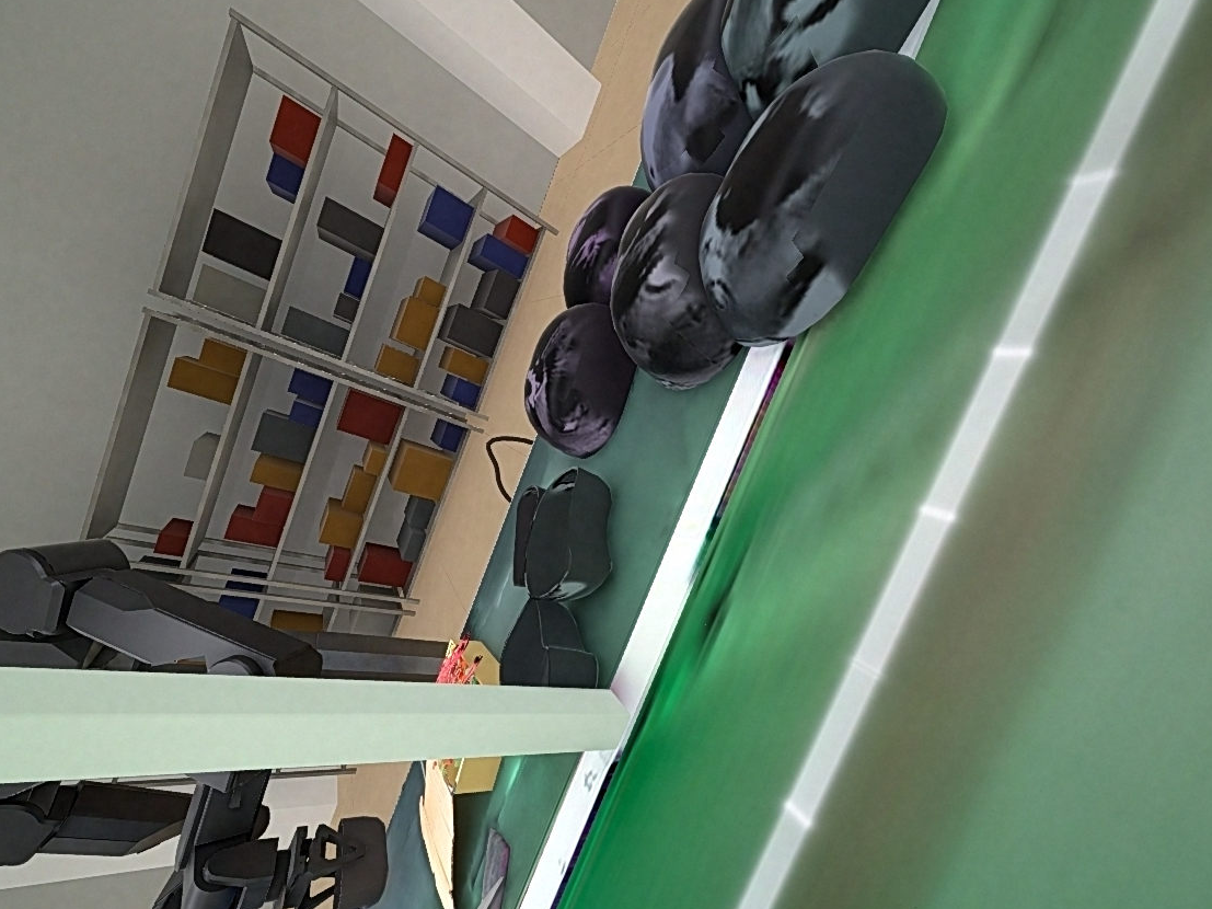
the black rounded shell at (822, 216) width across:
14.5 cm.
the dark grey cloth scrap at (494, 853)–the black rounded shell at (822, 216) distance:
73.8 cm.
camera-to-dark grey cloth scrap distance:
54.6 cm.
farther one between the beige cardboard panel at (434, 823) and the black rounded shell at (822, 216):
The beige cardboard panel.
